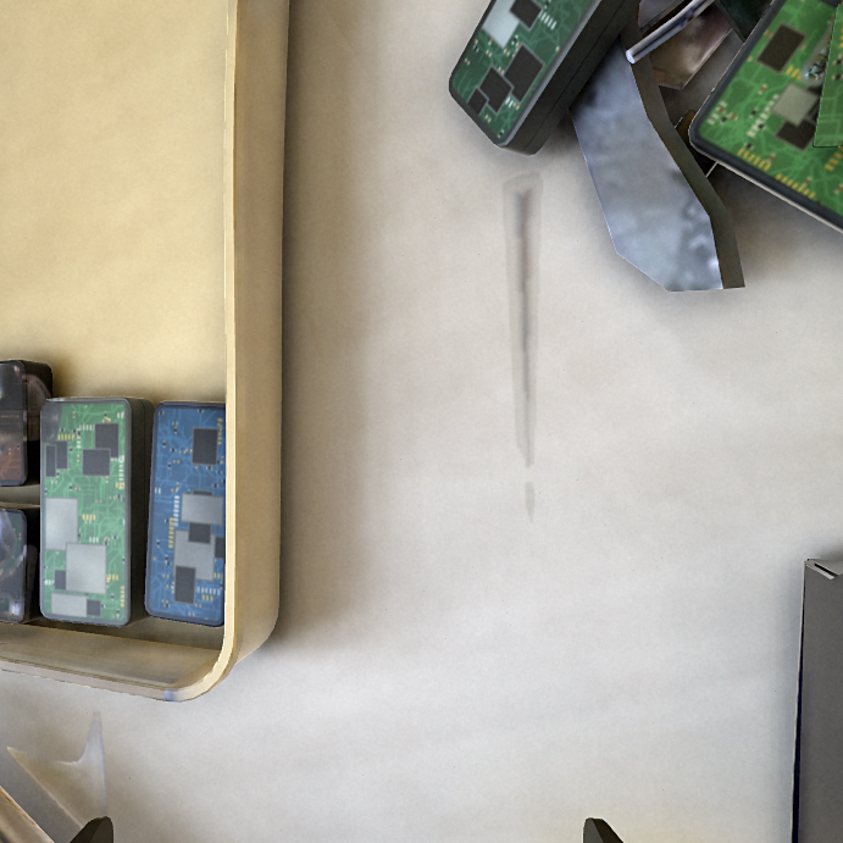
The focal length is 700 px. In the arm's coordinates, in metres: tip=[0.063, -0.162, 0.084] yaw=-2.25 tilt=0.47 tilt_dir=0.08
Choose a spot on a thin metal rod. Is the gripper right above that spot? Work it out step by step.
Thin metal rod: at (650, 42)
Going straight down, the gripper lands at: (498, 600)
Error right in the image ≈ 0.041 m
Error up in the image ≈ 0.146 m
Image right, in the arm's axes = (cos(yaw), sin(yaw)) = (cos(-2.25), sin(-2.25)) = (-0.628, -0.778)
Image up, in the arm's axes = (-sin(yaw), cos(yaw)) = (0.778, -0.628)
Move = error right × image right + error up × image up = 0.041 × (-0.628, -0.778) + 0.146 × (0.778, -0.628) = (0.088, -0.124) m
Goal = tip + move = (0.063, -0.162) + (0.088, -0.124) = (0.151, -0.286) m
Distance to move = √(0.088² + (-0.124)²) = 0.152 m
Lined up (within 0.02 m)? 0.152 ≥ 0.02, so no
